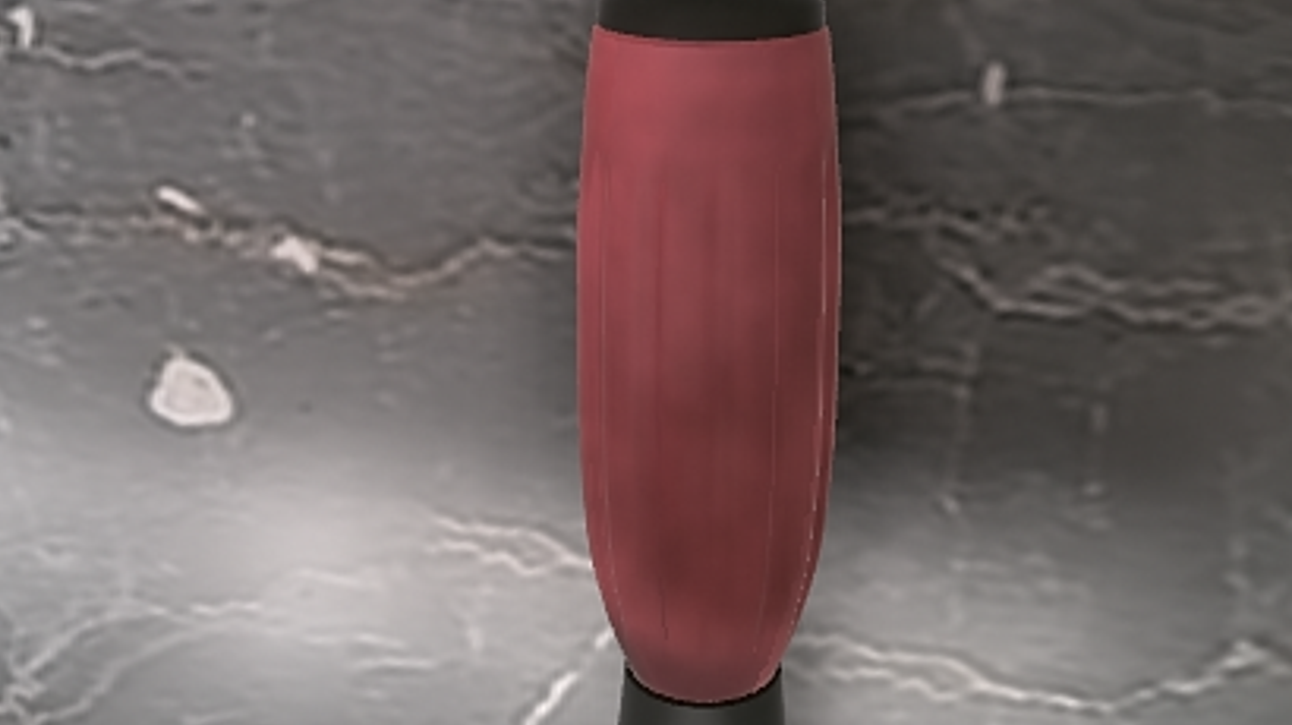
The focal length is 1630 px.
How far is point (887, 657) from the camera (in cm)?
16.0
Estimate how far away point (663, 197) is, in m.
0.128
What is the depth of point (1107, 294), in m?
0.154
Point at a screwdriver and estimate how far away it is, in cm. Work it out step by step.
Pixel: (663, 275)
Opposite edges: (579, 444), (835, 444)
Apparent size = 835 - 579 = 256 px
Actual size ≈ 2.2 cm
Depth = focal length * actual size / apparent size = 1630 * 2.2 / 256 = 14.0 cm
